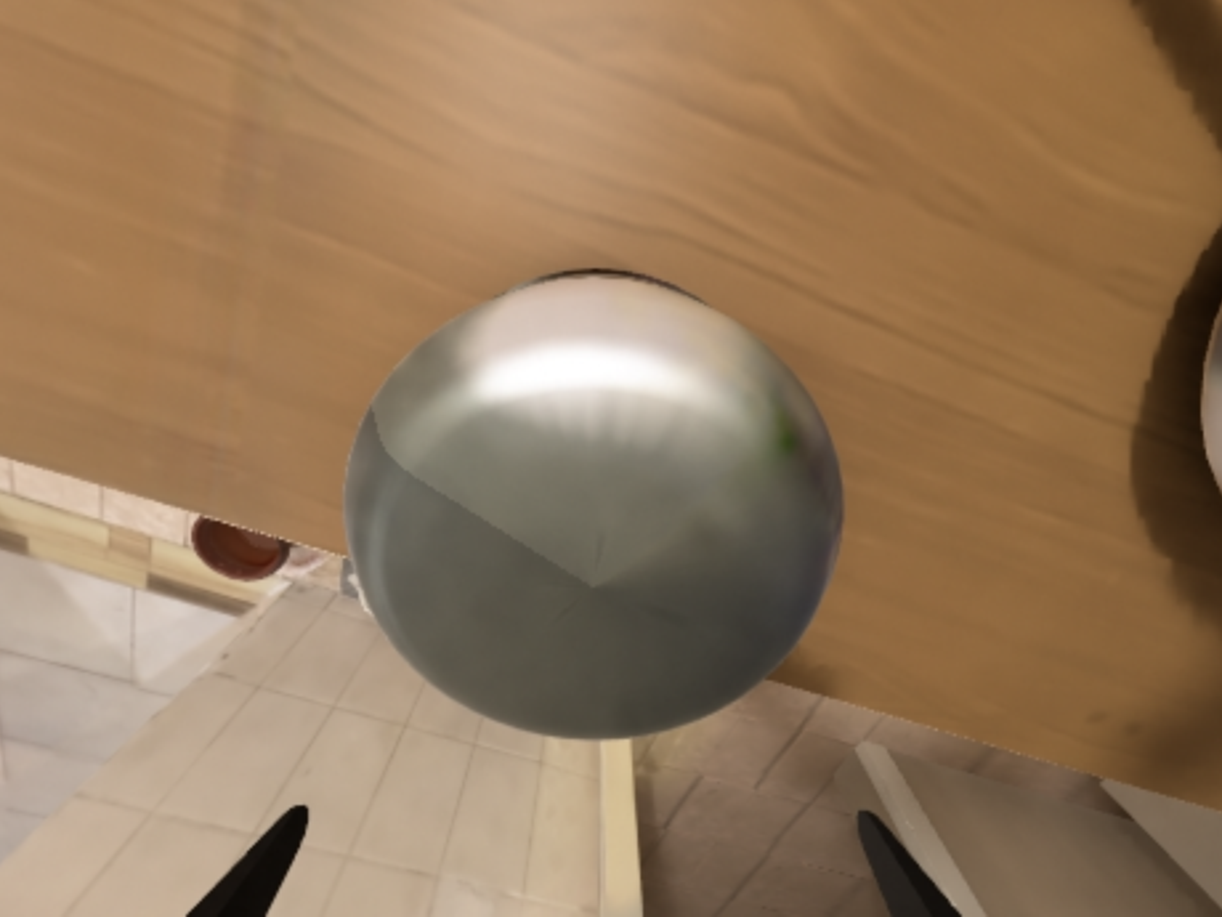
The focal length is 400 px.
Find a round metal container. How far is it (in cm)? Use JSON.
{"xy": [657, 514], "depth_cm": 7.4}
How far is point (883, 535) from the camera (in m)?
0.147
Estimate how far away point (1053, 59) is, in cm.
10.3
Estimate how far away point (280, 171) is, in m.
0.111
